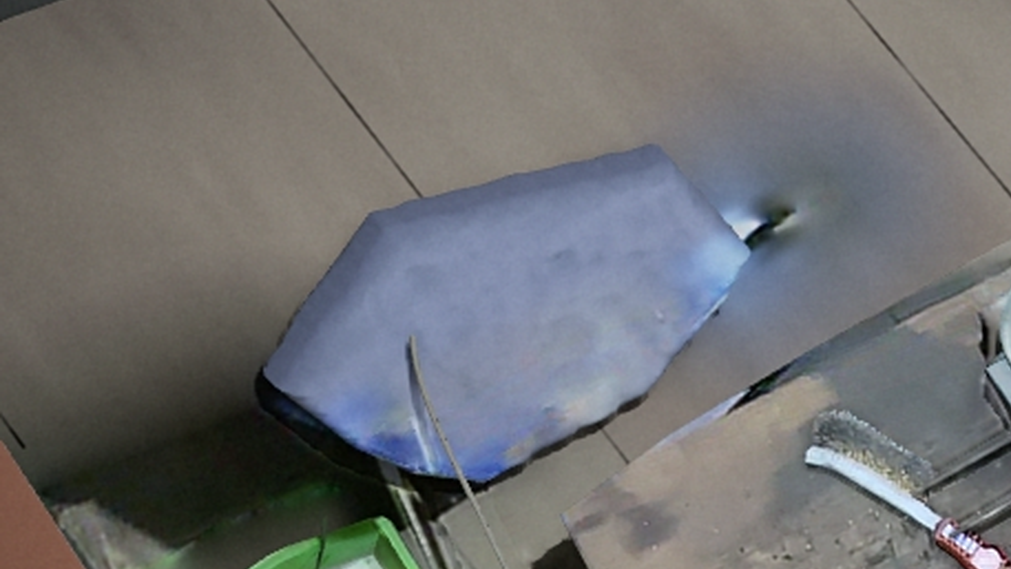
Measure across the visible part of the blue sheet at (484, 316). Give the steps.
True span ≈ 50.1 cm
Opposite edges: (310, 411), (705, 197)
Span in the image = sqrt((705 - 310)^2 + (411 - 197)^2) = 449 px
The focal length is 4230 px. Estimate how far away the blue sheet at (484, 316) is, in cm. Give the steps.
Distance = focal length * true span / span in the image = 4230 * 50.1 / 449 = 472.0 cm
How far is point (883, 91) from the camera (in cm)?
487.6
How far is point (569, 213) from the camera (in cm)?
473.7
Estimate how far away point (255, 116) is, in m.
4.922
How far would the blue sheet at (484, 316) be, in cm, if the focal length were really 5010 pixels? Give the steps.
Distance = focal length * true span / span in the image = 5010 * 50.1 / 449 = 559.0 cm
